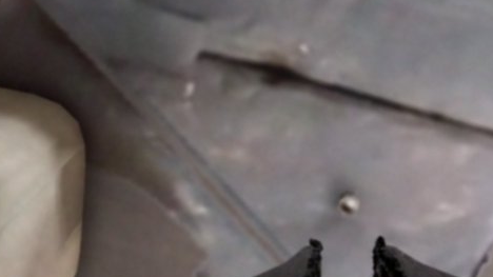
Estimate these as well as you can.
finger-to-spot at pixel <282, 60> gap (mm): 73
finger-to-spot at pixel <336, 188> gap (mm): 43
